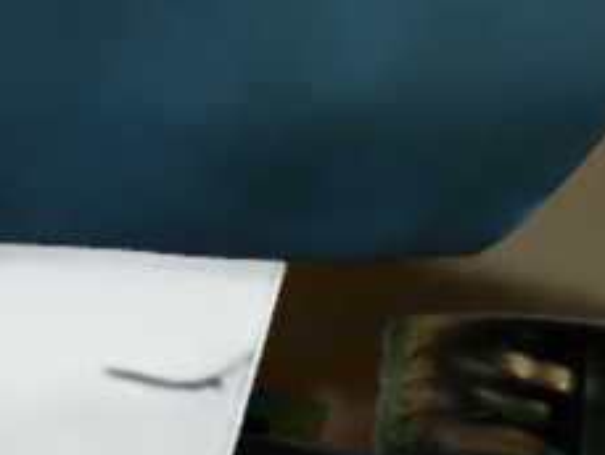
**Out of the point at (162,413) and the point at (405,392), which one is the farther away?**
the point at (405,392)

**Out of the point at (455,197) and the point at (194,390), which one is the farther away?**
the point at (194,390)

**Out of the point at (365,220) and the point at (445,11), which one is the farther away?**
the point at (365,220)

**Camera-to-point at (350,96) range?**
approx. 8.4 inches

